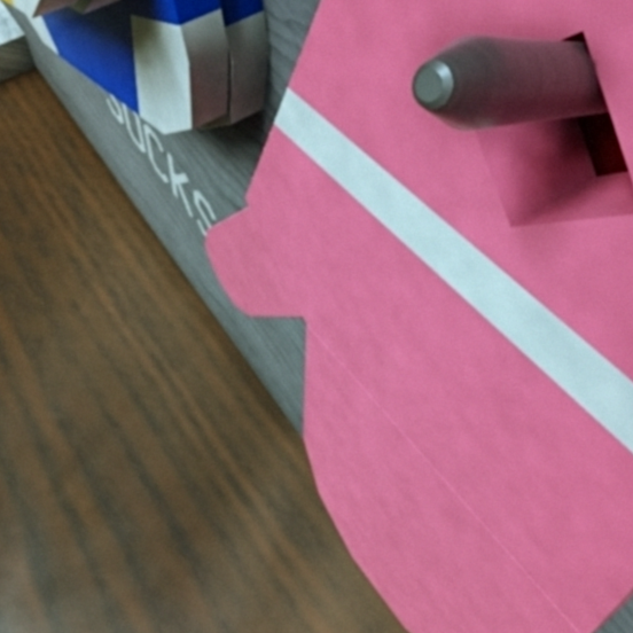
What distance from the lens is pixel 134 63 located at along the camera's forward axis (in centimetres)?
13.2

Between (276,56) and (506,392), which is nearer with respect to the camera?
(506,392)

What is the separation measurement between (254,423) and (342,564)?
5.9 centimetres

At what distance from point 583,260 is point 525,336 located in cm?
1.2

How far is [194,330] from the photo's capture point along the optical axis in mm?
271

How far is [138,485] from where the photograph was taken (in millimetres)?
242

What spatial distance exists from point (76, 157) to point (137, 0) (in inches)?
8.13

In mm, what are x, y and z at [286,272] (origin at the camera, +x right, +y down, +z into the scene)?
(-5, -7, 105)

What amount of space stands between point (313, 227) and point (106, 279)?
20.7 cm

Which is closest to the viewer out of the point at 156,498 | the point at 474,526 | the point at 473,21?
the point at 473,21

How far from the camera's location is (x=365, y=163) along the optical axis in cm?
7.2

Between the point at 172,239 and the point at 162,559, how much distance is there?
119 millimetres

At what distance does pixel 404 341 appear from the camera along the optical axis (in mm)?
84

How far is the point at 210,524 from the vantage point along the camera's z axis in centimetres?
23.9

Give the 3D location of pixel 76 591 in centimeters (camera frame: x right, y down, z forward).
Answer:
(-8.1, 9.2, 22.5)

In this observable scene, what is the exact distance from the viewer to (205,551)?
23.5 centimetres

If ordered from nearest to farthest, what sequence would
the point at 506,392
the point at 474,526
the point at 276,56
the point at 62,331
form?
the point at 506,392, the point at 474,526, the point at 276,56, the point at 62,331

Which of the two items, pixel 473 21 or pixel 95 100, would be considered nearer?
pixel 473 21

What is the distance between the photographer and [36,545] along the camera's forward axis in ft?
0.756

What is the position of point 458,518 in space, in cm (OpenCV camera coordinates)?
(2.0, 2.8, 9.6)

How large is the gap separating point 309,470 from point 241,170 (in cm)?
12.8

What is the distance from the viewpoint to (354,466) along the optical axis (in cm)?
12.2

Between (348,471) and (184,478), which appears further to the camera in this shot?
(184,478)
